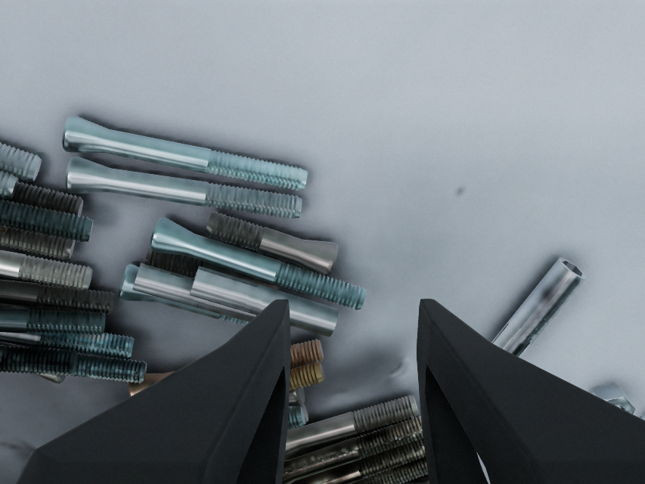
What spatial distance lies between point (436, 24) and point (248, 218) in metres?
0.079

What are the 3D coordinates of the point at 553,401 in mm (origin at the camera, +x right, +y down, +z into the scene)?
(28, 19, 88)

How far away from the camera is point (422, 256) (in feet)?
0.757

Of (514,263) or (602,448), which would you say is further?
(514,263)

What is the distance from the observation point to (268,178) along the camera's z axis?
20.8 cm

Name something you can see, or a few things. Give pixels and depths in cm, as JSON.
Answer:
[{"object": "silver bolt", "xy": [272, 204], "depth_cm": 21.3}, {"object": "metal cylinder", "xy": [299, 308], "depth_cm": 21.6}]

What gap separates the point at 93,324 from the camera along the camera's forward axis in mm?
223

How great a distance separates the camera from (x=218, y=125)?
209 millimetres

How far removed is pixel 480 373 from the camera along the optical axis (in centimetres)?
9.8

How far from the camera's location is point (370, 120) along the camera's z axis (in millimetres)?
209

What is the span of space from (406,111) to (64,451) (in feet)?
0.504

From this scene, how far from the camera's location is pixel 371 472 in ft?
0.833

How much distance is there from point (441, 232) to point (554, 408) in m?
0.144

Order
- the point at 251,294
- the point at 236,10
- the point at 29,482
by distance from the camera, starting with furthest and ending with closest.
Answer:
the point at 251,294 → the point at 236,10 → the point at 29,482

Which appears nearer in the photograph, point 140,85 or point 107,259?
point 140,85

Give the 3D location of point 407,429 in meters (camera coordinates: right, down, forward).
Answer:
(0.029, 0.064, 0.248)

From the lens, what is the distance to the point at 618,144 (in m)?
0.214

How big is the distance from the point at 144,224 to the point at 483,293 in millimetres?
111
